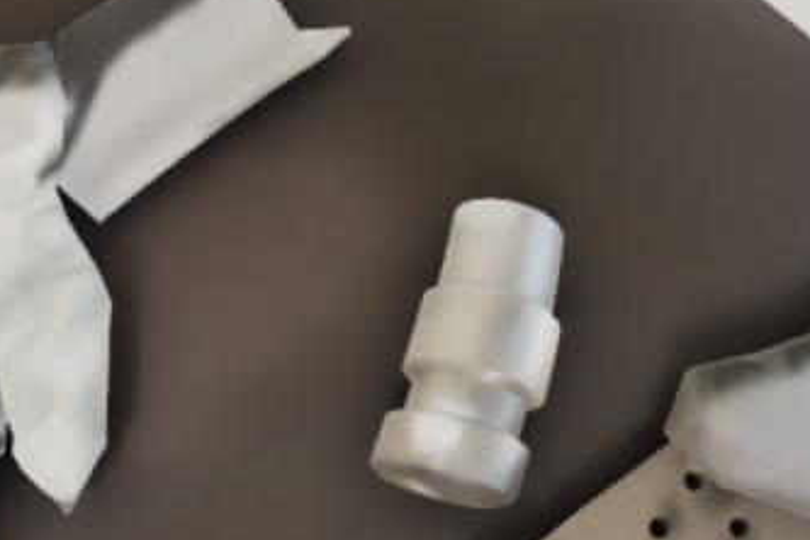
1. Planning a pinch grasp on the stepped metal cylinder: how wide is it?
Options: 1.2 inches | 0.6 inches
0.6 inches
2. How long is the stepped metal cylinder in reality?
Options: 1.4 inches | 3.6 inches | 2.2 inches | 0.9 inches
1.4 inches
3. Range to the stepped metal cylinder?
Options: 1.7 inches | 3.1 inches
3.1 inches
